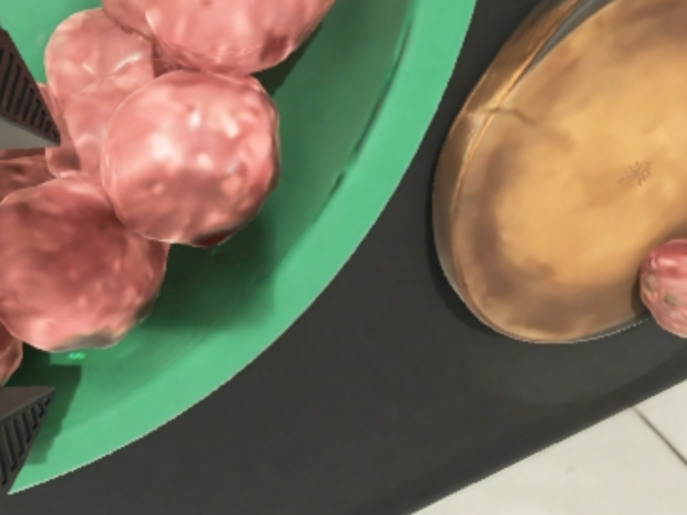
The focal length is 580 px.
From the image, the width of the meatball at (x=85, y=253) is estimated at 6.8 cm.
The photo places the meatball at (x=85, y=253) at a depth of 20.6 cm.
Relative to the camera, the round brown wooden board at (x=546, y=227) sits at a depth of 36.0 cm.
